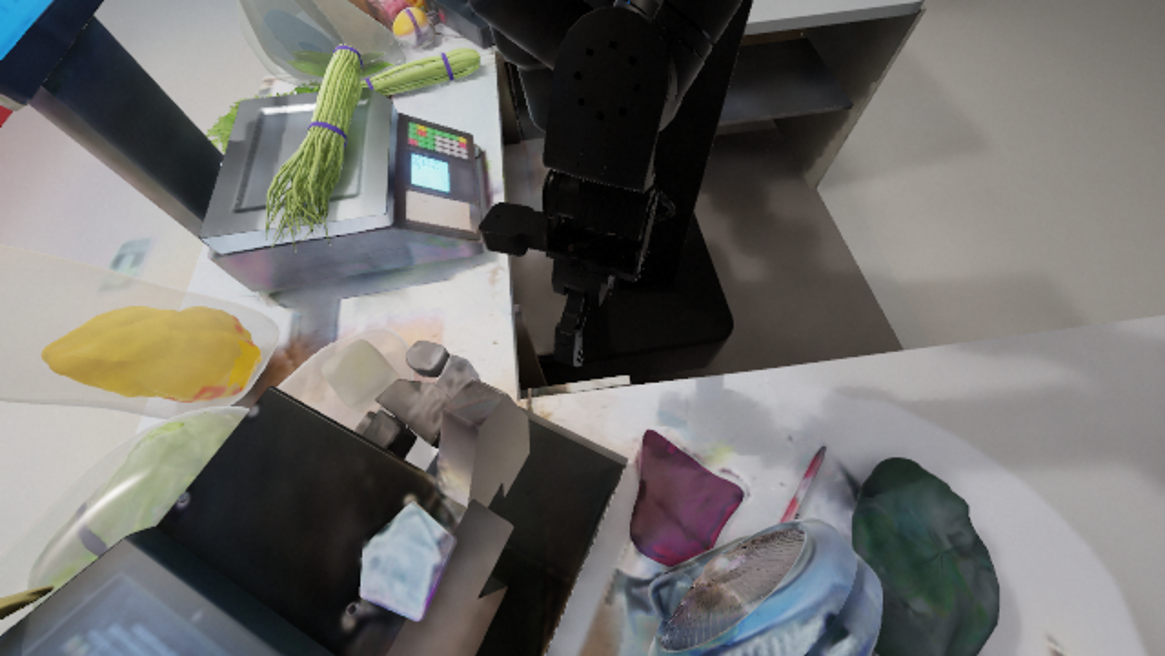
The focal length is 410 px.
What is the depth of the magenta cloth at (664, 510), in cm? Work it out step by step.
Physical size ~ 15.0 cm
Edges: (639, 551), (696, 462)
Size in pixels = sqrt((696 - 639)**2 + (551 - 462)**2) = 106 px
Depth = focal length * physical size / size in pixels = 410 * 15.0 / 106 = 58.0 cm
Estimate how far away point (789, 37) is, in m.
1.77
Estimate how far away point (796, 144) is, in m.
1.90
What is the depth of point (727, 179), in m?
1.89
